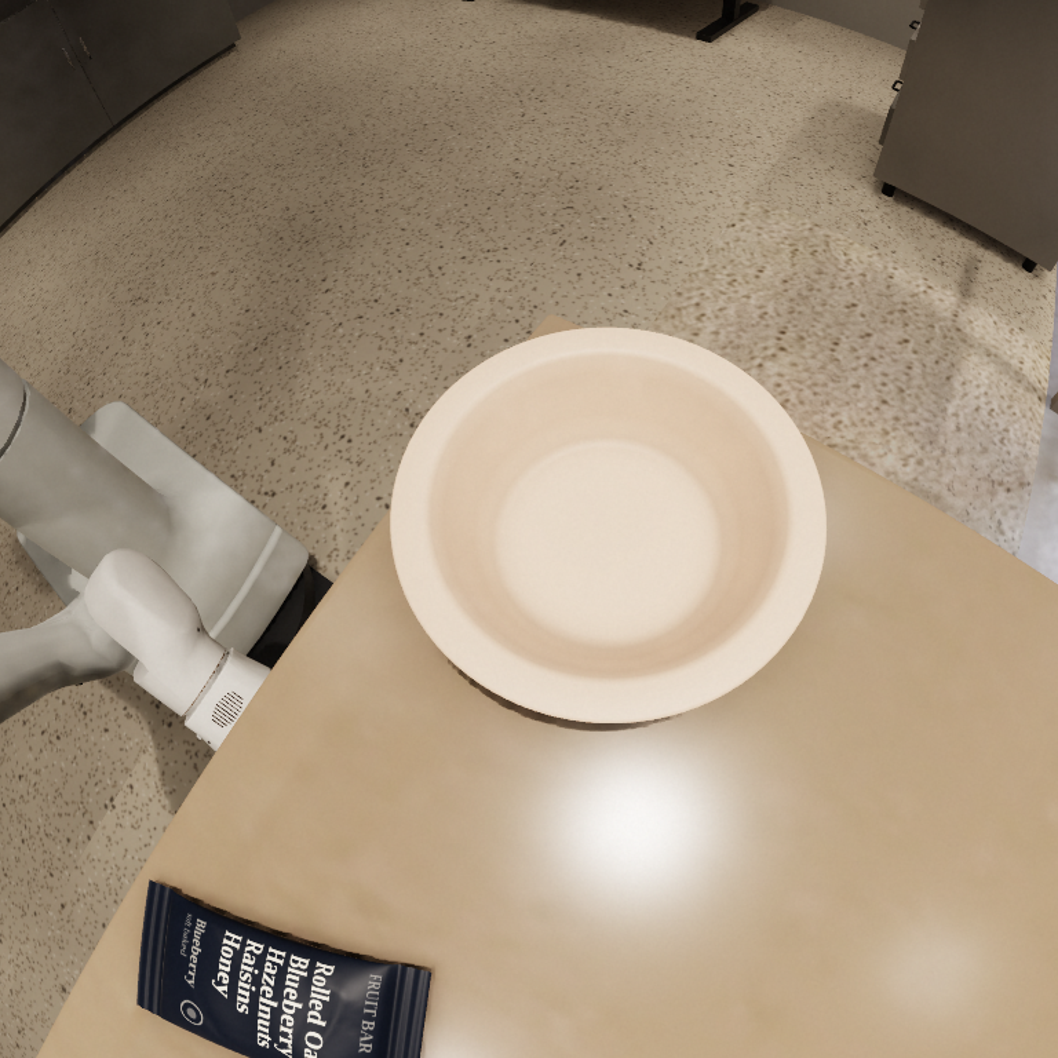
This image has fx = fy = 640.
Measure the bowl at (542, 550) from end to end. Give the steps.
Real span ≈ 15.6 cm
Endpoints: (389, 525), (826, 525)
Span in pixels = 826 − 389 = 437 px
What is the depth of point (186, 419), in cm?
141.8
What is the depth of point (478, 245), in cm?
159.6
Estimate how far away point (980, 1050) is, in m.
0.158
